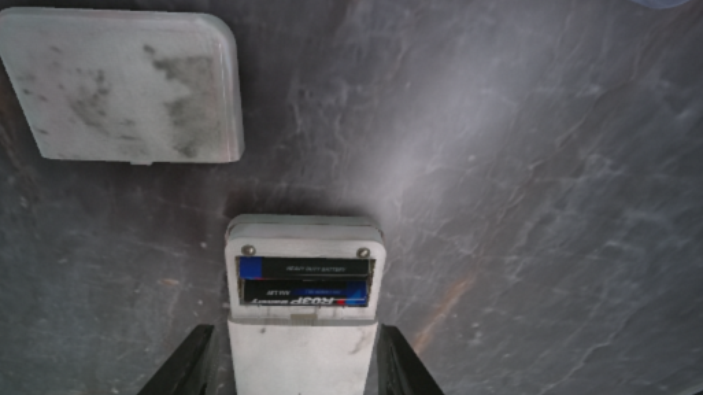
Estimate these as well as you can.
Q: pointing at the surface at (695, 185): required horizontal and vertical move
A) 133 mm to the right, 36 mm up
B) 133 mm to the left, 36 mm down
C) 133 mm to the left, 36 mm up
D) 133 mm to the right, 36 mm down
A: A
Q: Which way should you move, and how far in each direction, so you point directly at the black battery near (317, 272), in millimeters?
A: 6 mm to the right, 14 mm up
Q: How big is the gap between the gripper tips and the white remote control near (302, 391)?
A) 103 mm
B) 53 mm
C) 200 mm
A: B
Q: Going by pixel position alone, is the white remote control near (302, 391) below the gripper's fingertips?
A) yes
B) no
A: A
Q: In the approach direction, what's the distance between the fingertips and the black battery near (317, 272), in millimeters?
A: 16 mm
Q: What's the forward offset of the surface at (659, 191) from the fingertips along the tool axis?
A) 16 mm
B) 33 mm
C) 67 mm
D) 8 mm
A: B
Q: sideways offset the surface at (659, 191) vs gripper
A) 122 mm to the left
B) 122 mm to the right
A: B
